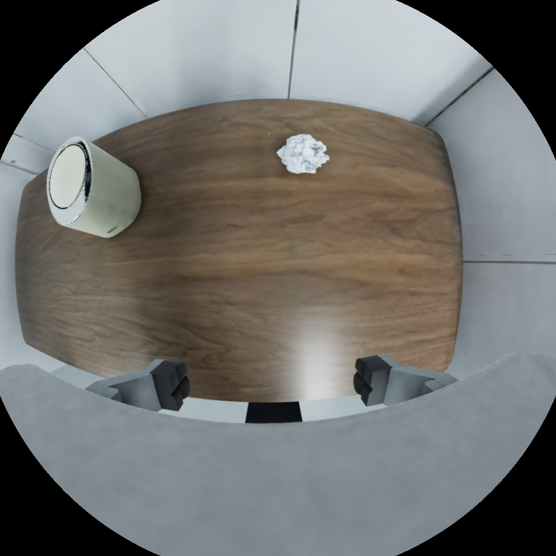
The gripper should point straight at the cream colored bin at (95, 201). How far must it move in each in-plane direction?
left by 26.0 cm, up by 15.1 cm

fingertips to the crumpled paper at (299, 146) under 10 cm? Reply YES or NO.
NO

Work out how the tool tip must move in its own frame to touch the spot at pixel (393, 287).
right by 21.9 cm, up by 1.5 cm, forward by 24.0 cm

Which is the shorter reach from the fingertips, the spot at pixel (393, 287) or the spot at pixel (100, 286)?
the spot at pixel (393, 287)

